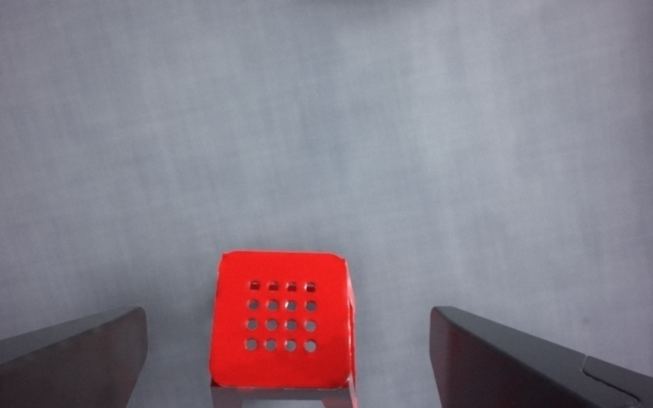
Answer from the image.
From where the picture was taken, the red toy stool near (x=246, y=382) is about 8.3 centimetres away.
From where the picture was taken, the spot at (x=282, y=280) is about 9.2 centimetres away.
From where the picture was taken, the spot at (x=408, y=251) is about 13.1 centimetres away.
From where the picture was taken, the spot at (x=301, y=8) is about 12.2 centimetres away.
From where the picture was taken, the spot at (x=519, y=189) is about 12.9 centimetres away.
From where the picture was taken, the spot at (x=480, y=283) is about 13.2 centimetres away.
